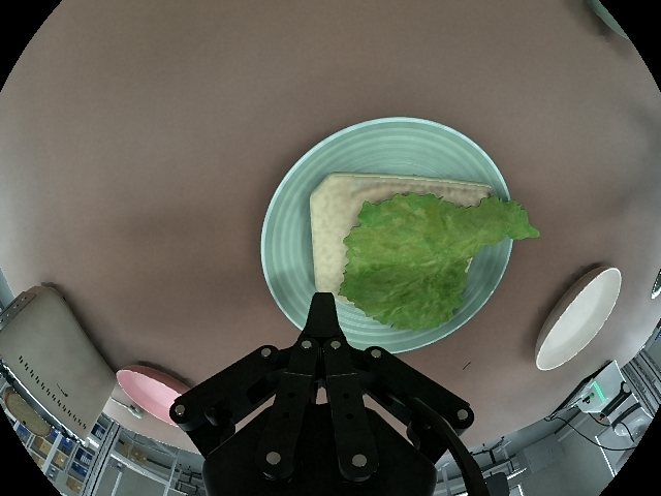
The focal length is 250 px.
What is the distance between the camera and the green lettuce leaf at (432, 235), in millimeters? Looks like 164 millimeters.
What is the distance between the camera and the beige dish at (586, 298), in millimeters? Looks like 239 millimeters.
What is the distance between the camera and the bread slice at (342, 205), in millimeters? Looks like 158 millimeters.
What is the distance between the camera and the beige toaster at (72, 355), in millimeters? Looks like 225 millimeters.
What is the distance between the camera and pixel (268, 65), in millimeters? Looks like 141 millimeters.
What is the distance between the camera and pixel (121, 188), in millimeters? Looks like 176 millimeters.
